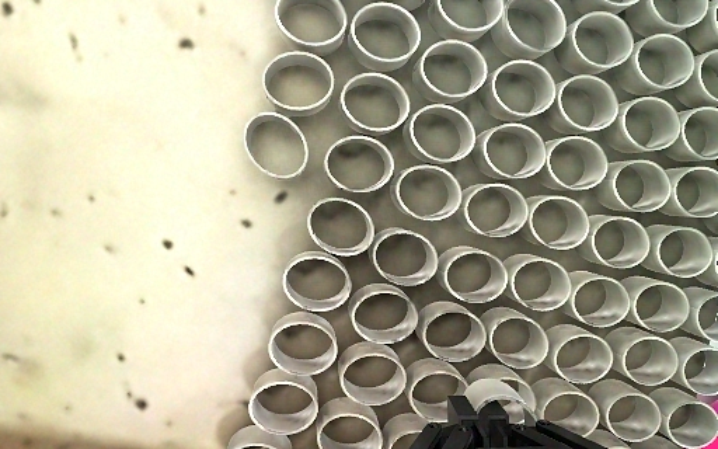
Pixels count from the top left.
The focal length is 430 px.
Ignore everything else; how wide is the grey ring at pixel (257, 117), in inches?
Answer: About 1.4 in.
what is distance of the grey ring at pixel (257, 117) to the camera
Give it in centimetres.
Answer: About 20.5 cm.
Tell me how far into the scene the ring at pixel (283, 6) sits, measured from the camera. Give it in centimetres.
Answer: About 21.3 cm.
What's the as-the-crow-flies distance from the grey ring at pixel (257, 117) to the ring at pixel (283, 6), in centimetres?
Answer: About 5.8 cm.
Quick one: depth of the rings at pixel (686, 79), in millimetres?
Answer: About 229 mm.
